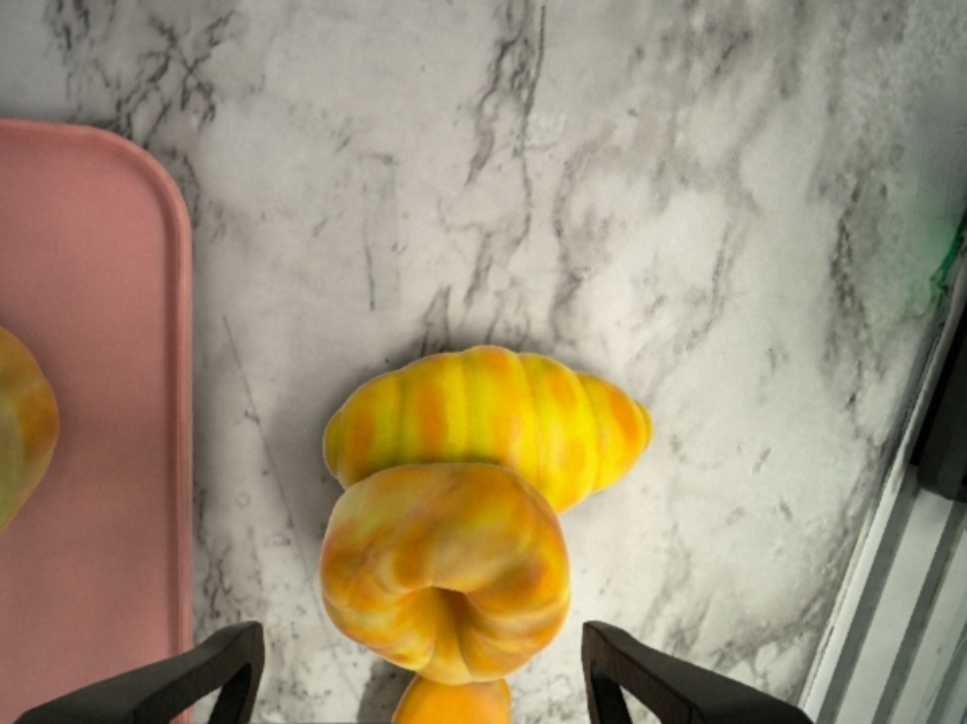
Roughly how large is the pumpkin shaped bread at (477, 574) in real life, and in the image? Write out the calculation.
True size ≈ 8.3 cm
Endpoints: (320, 574), (569, 574)
Apparent size = 569 − 320 = 249 px
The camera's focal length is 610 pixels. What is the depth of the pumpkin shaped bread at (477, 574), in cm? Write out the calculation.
Depth = focal length × true size / apparent size = 610 × 8.3 / 249 = 20.3 cm
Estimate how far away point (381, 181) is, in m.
0.233
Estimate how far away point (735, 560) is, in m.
0.278
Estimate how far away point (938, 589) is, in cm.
29.4
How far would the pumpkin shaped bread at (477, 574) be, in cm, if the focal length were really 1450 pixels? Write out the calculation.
Depth = focal length × true size / apparent size = 1450 × 8.3 / 249 = 48.3 cm
